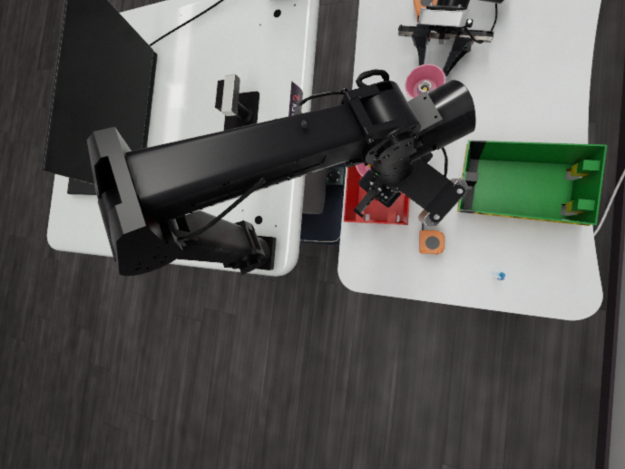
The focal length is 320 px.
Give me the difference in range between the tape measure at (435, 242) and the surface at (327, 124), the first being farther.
353 millimetres.
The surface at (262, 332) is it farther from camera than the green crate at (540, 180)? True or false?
True.
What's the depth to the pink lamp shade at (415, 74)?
597 millimetres.
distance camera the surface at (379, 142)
280 millimetres.
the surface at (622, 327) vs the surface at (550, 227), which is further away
The surface at (622, 327).
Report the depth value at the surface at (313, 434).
1370 millimetres.
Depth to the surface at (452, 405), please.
1210 millimetres.
